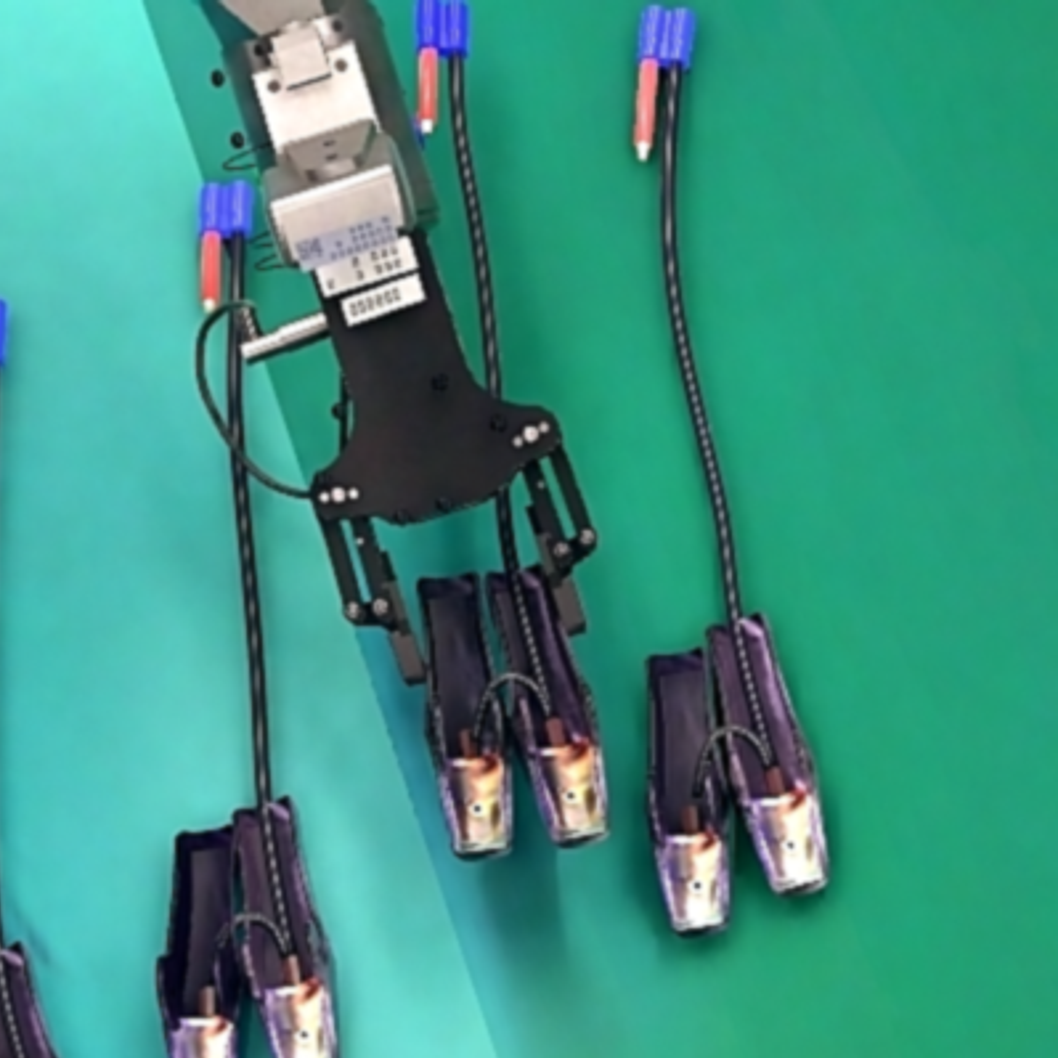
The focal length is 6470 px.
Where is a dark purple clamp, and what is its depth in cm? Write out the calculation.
Pixel: (475, 730)
Opposite edges: (426, 687), (574, 663)
Size in pixels = √((574 - 426)² + (687 - 663)²) = 150 px
Actual size ≈ 5.2 cm
Depth = focal length × actual size / size in pixels = 6470 × 5.2 / 150 = 224.3 cm
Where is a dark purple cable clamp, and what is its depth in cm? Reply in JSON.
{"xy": [791, 804], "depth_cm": 226.5}
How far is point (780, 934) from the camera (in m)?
2.248
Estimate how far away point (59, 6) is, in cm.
251.8
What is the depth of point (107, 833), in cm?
230.9
